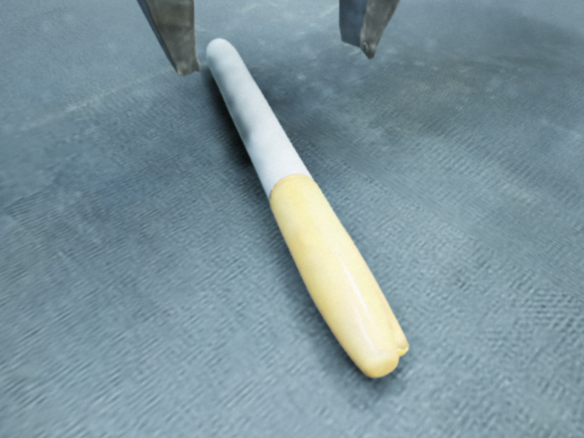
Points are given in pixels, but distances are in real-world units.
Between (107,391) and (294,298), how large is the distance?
4.3 cm

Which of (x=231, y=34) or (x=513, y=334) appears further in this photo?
(x=231, y=34)

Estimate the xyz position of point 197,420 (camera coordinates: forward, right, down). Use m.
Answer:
(0.097, -0.017, 0.036)

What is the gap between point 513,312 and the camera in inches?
4.73

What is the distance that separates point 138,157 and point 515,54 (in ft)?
0.506

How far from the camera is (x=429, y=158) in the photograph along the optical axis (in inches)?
6.34

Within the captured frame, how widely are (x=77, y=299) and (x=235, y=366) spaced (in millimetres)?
38

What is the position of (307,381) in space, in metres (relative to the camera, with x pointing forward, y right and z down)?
(0.105, 0.003, 0.031)

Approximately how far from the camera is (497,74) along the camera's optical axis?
203 mm

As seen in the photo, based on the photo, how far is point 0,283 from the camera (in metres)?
0.117

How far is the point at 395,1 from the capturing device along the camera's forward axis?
5.41 inches

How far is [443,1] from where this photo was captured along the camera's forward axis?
0.837ft

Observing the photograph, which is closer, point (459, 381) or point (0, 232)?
point (459, 381)

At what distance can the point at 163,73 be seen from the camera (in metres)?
0.191

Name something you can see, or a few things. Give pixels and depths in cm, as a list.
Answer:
- white pen (280, 163): 13.5 cm
- pen cap (336, 269): 10.9 cm

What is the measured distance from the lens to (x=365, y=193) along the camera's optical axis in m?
0.147

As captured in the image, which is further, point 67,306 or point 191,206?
point 191,206
